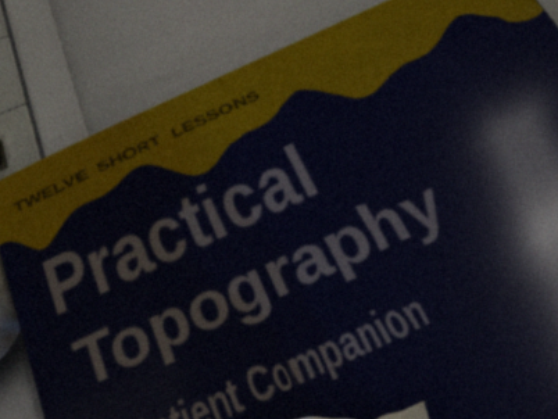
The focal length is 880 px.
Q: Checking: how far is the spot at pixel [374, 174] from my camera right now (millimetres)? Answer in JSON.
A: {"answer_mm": 252}
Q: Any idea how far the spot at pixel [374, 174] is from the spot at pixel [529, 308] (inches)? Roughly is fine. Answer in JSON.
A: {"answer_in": 2}
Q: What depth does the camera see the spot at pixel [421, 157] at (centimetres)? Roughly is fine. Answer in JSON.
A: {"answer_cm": 25}
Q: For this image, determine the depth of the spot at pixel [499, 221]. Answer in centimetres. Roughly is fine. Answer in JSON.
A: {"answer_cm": 24}
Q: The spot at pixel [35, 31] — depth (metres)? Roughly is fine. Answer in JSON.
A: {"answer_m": 0.36}
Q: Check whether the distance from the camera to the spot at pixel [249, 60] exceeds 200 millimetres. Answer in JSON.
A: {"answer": true}
